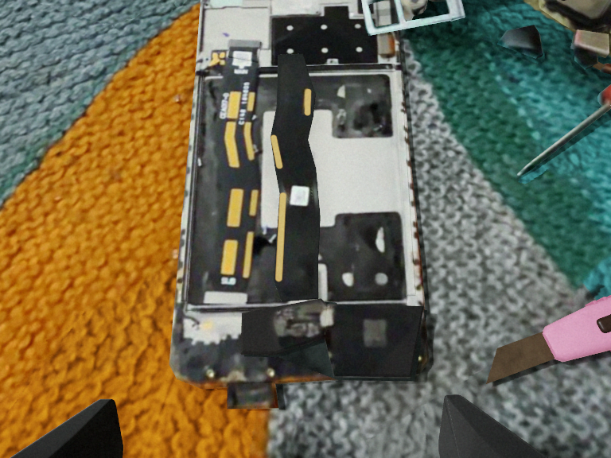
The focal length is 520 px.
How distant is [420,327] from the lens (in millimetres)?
143

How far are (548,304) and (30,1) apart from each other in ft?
0.68

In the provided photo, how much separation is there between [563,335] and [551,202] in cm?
4.3

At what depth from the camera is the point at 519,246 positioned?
15.4 centimetres

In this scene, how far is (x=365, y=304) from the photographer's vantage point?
0.463ft

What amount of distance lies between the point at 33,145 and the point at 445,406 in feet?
0.49

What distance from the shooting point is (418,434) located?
0.14 m

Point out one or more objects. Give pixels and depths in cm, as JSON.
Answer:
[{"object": "black phone component", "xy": [310, 343], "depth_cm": 14.0}, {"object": "red screwdriver", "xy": [605, 95], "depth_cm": 16.5}, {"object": "white sim tray", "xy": [454, 5], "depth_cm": 17.7}, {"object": "dark angular shard", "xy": [533, 48], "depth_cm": 17.8}, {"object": "pink utility knife", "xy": [576, 327], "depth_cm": 13.8}]

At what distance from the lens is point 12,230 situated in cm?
15.9

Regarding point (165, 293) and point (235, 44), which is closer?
point (165, 293)

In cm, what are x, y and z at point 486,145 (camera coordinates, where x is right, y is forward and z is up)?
(5.8, 16.7, 2.7)

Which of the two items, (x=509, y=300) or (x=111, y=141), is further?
(x=111, y=141)

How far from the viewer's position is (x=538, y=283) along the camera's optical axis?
0.15 meters

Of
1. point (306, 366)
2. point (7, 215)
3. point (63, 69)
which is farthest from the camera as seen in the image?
point (63, 69)

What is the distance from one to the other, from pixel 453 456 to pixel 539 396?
56 millimetres

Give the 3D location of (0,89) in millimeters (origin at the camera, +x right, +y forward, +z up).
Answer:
(-106, 179, 48)

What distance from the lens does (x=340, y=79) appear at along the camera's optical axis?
0.570 feet

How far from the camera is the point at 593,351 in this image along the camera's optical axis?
0.445 ft
